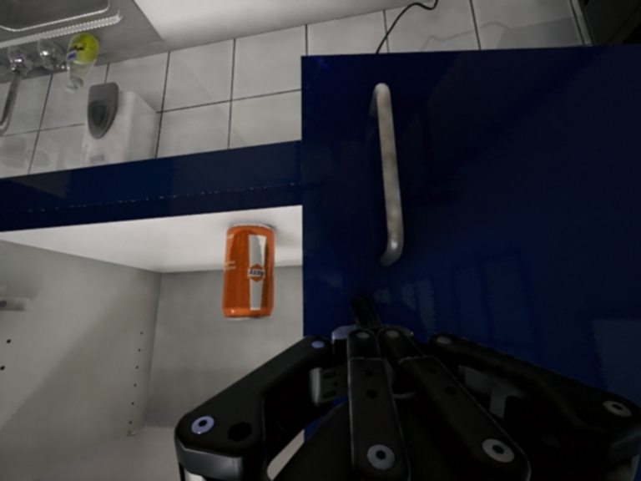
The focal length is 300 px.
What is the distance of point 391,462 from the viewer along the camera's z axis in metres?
0.062

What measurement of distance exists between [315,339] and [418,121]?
161 mm

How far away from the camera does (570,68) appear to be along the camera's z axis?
209 mm

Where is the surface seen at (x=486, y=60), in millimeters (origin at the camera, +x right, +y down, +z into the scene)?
(118, -128, 212)

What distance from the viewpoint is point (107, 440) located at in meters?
0.510

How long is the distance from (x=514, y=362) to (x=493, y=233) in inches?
3.94

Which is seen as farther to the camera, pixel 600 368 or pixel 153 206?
pixel 153 206

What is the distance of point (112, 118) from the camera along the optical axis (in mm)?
694

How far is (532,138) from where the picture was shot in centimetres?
19.6

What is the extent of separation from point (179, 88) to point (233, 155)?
2.165 feet

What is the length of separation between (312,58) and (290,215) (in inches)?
5.88

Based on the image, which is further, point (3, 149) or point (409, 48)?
point (3, 149)

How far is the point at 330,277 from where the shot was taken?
0.176 m

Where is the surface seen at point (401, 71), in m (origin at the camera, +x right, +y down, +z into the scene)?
(0.058, -0.120, 0.211)

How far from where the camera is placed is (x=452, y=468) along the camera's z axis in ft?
0.220

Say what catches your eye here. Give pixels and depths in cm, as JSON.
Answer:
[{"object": "orange can", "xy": [254, 293], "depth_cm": 31.5}, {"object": "yellow dish soap bottle", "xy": [77, 53], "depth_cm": 77.2}, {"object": "tap spout", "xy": [13, 82], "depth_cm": 81.8}, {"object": "grey dispenser panel", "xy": [104, 113], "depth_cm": 69.0}]

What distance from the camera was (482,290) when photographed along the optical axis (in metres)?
0.172

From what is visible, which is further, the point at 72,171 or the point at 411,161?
the point at 72,171
